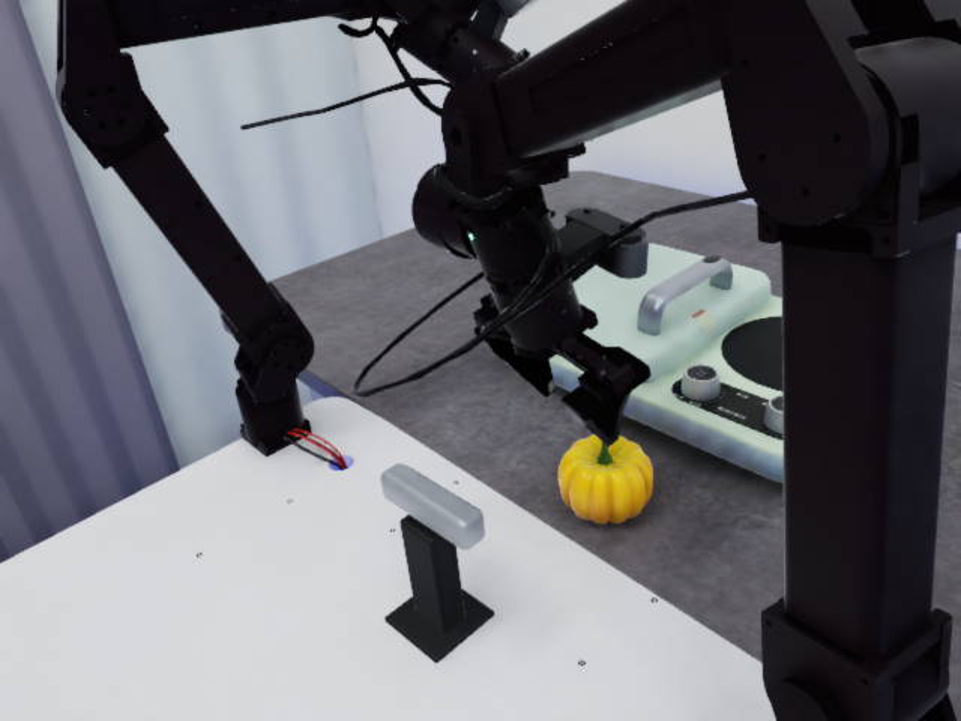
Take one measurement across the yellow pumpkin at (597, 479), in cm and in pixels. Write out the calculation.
Real size: about 7.9 cm
Endpoints: (558, 479), (653, 479)
Size in pixels = 653 - 558 = 95 px
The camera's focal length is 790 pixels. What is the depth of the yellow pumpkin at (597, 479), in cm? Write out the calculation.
Depth = focal length * real size / size in pixels = 790 * 7.9 / 95 = 65.7 cm
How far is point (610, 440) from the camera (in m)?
0.603
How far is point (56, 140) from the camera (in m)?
1.522
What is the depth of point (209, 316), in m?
1.915
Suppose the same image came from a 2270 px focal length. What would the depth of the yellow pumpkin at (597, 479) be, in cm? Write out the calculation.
Depth = focal length * real size / size in pixels = 2270 * 7.9 / 95 = 188.8 cm
